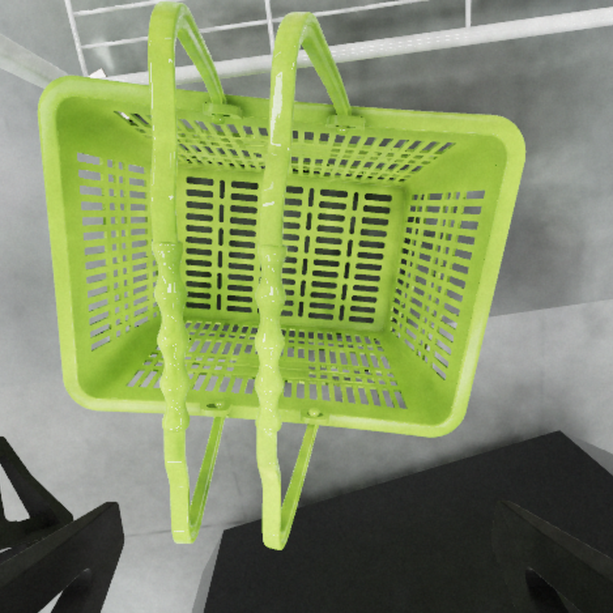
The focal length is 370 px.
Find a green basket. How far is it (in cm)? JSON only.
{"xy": [442, 404], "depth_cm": 33.2}
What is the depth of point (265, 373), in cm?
15.1
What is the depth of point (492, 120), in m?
0.255
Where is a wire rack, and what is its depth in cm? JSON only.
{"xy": [408, 43], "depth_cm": 30.7}
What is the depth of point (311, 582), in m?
0.412
